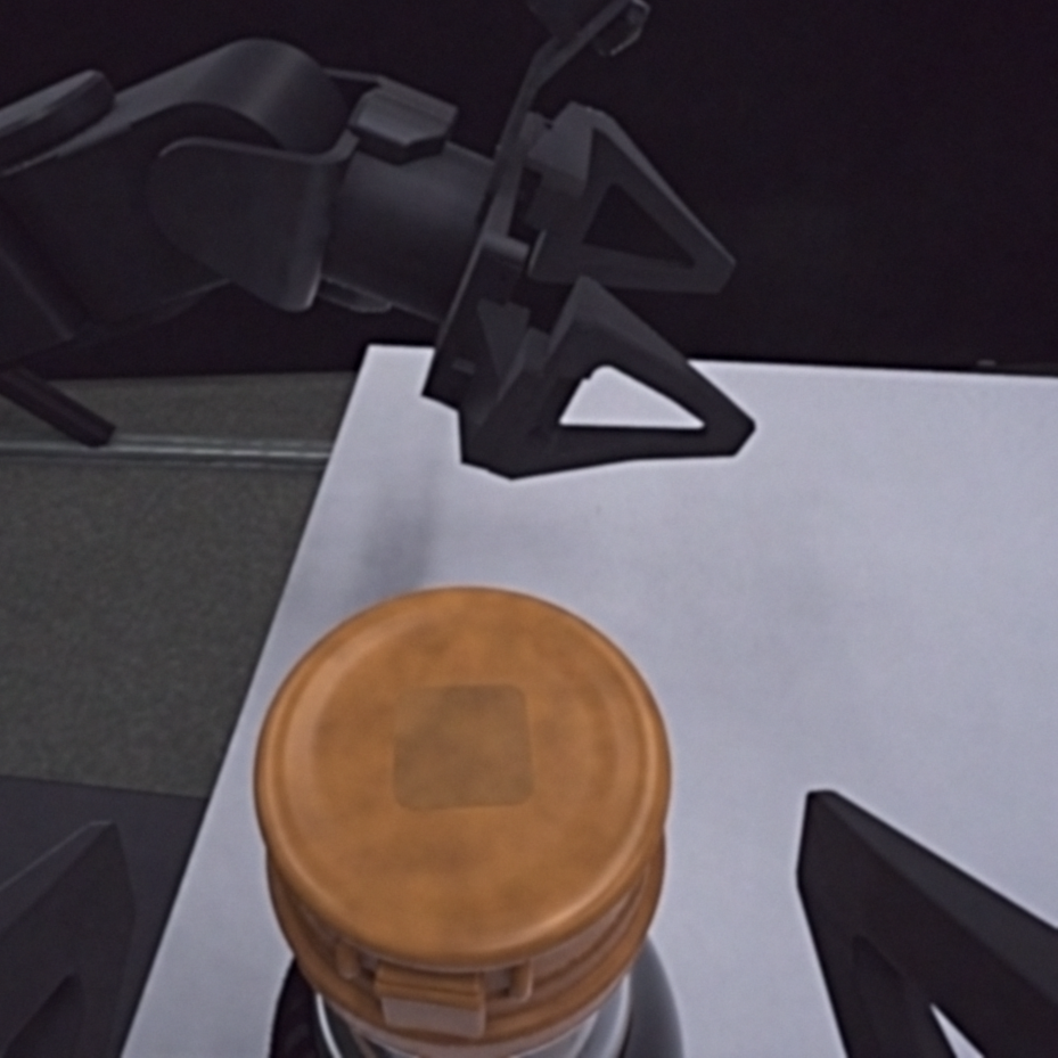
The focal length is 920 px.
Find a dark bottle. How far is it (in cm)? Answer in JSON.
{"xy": [478, 784], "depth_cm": 8.5}
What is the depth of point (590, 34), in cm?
25.7
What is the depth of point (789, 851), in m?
0.321
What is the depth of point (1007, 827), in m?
0.326
